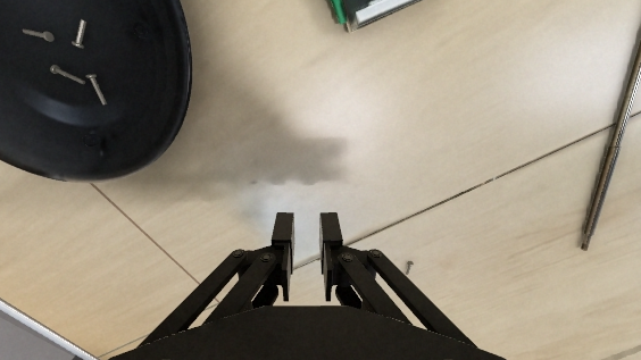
**Question:** For this image, determine the depth of the thin metal rod located at (590, 226).
**Answer:** 18 cm

**Question:** is the camera less than 5 cm away from the spot at pixel (7, 83)
(yes/no)
**Answer:** No

**Question:** Judge whether the spot at pixel (325, 341) lies more than 7.8 cm away from the camera. (yes/no)
**Answer:** No

**Question:** distance camera the spot at pixel (160, 30)
**Answer:** 11 cm

